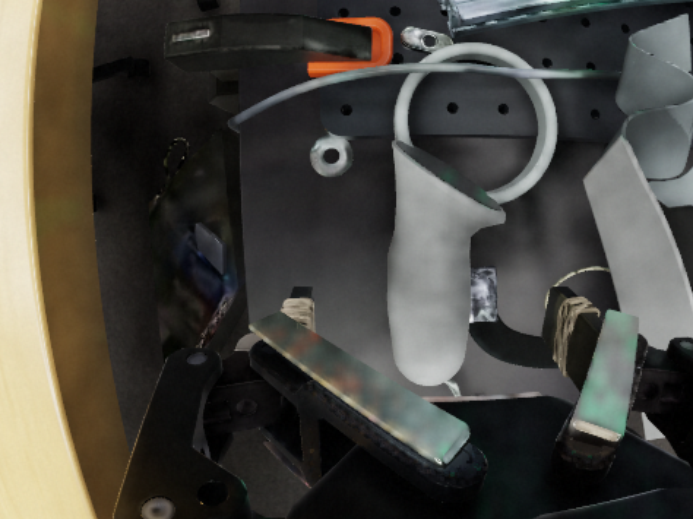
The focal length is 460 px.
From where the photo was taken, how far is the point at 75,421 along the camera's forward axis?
0.108 m

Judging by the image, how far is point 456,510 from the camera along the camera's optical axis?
0.067 meters

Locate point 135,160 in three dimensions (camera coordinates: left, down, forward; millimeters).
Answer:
(547, -258, 1092)

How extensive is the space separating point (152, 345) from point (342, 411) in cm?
121.2

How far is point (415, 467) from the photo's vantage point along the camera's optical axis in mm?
71

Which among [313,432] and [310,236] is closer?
[313,432]

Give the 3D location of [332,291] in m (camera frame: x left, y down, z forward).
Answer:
(0.007, 0.016, 0.236)

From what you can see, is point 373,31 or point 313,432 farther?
point 373,31

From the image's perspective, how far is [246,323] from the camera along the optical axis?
114.1 cm

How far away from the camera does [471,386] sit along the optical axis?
238 millimetres

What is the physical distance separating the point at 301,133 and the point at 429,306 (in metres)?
0.107

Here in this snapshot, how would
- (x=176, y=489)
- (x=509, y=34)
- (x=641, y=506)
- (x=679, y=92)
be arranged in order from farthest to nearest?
(x=509, y=34) → (x=679, y=92) → (x=176, y=489) → (x=641, y=506)

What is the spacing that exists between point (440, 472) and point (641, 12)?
26.0 centimetres

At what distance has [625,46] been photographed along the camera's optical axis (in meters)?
0.198

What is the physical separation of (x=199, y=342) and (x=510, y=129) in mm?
711

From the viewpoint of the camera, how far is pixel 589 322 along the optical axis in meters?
0.128

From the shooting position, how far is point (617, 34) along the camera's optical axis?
0.197 metres
